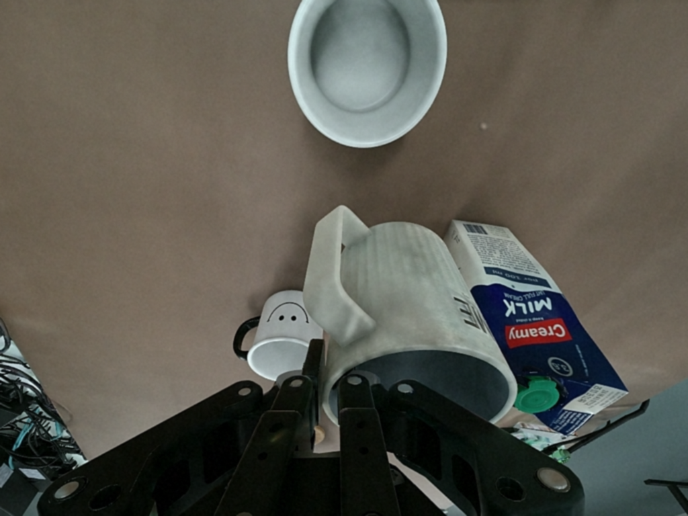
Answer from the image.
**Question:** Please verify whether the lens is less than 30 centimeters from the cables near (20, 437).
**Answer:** no

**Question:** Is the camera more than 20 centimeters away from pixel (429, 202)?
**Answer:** yes

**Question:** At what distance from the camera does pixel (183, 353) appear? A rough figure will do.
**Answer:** 50 centimeters

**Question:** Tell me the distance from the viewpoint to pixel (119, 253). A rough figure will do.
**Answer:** 37 centimeters

